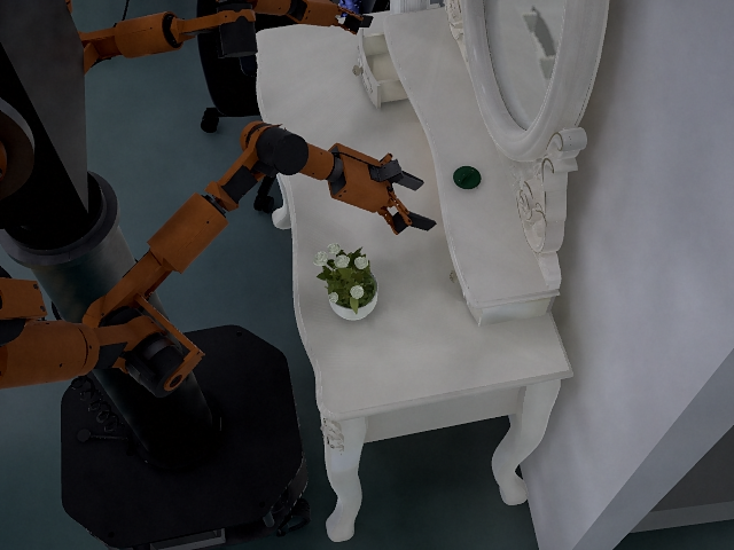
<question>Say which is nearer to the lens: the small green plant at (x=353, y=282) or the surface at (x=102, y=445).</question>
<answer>the small green plant at (x=353, y=282)</answer>
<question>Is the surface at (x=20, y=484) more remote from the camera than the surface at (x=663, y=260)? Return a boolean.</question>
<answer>true</answer>
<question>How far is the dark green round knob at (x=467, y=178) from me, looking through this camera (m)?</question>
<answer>1.59 m</answer>
